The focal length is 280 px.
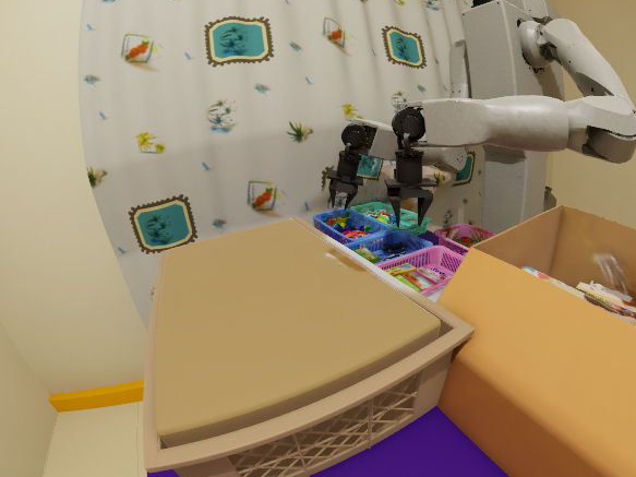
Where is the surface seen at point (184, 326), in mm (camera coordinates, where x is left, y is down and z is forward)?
(143, 95, 272)

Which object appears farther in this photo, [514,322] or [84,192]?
[84,192]

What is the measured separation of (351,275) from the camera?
0.35 m

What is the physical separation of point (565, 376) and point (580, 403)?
0.096 feet

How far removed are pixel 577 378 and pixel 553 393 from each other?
24mm

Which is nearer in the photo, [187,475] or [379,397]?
[187,475]

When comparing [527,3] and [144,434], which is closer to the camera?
[144,434]

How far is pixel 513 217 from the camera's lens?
777 mm

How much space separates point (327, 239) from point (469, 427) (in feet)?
1.18

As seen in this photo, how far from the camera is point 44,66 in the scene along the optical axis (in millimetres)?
467

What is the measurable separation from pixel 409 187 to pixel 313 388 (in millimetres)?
450

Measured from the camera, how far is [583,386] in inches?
5.19

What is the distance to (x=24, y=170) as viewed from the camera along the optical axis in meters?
0.54

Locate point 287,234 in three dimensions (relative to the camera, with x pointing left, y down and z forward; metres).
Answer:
(0.055, -0.008, 0.507)

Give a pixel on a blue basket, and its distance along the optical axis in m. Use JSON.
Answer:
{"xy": [400, 237], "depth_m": 0.723}

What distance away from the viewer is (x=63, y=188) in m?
0.63

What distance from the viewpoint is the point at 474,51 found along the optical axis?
26.16 inches

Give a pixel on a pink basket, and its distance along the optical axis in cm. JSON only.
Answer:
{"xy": [434, 260], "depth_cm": 61.3}

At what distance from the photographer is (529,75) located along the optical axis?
583mm
